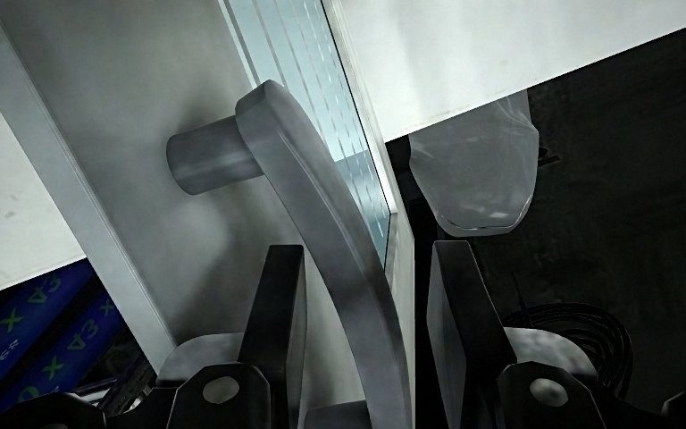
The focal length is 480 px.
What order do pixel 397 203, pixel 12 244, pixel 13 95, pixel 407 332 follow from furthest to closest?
pixel 12 244
pixel 397 203
pixel 407 332
pixel 13 95

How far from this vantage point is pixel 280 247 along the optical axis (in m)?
0.098

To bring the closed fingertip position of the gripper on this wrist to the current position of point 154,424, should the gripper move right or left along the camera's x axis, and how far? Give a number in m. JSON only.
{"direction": "left", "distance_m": 0.029}

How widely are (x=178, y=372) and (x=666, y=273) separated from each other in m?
1.694

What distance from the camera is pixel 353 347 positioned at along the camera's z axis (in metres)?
0.105

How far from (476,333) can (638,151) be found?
4.830 ft

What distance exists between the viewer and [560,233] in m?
1.430

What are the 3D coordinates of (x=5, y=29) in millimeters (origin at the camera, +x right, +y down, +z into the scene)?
(-46, -25, 66)

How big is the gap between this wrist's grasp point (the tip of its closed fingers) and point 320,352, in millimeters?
51

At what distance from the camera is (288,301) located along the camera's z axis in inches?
3.18

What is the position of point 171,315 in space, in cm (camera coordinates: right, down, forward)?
(-3.0, 1.8, 8.4)

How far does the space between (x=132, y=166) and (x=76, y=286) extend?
42.15 inches

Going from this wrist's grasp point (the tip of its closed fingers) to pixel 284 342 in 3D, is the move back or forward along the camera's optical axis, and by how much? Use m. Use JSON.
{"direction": "back", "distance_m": 0.034}

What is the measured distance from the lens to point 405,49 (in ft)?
1.493

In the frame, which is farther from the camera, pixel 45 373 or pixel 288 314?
pixel 45 373

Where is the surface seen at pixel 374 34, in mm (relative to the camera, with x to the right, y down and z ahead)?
(30, -170, 453)

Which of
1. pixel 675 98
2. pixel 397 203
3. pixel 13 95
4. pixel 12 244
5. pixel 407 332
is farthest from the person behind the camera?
pixel 675 98

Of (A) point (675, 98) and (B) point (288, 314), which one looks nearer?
(B) point (288, 314)

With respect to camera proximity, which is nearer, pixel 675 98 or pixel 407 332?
pixel 407 332

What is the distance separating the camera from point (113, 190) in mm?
78

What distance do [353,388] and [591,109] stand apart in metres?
1.334

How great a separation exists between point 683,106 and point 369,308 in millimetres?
1472

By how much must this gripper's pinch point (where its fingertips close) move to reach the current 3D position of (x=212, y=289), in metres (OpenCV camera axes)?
(-0.032, 0.000, -0.007)

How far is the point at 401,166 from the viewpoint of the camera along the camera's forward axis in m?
1.415

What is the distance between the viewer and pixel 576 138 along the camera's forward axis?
131.2 cm

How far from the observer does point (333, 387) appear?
15.1 cm

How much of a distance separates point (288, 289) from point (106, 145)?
0.039 m
